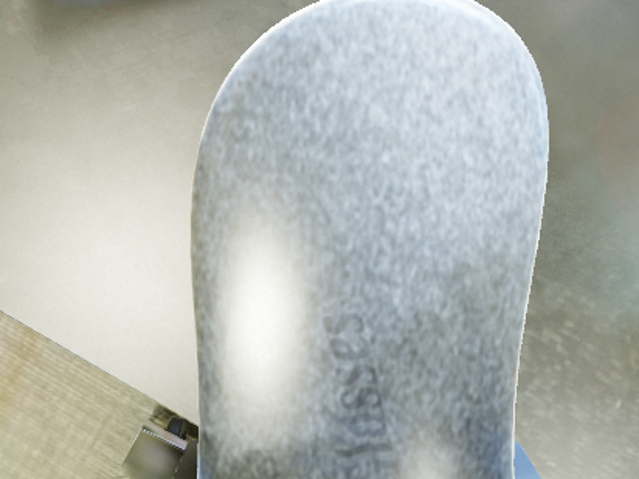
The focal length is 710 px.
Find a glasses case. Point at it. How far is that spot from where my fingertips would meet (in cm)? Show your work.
Where the fingertips would meet: pixel (352, 467), depth ≈ 18.5 cm
Glasses case: pixel (379, 118), depth ≈ 13.2 cm
Ahead = object depth - fingertip depth = 13.2 - 18.5 = -5.3 cm
Right of the fingertips ≈ 0.3 cm
Down from the fingertips ≈ -8.1 cm
Distance = √(ahead² + right² + down²) = √((-5.3)² + 0.3² + (-8.1)²) = 9.7 cm
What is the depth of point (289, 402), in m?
0.138
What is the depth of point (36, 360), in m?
1.040
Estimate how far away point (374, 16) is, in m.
0.132
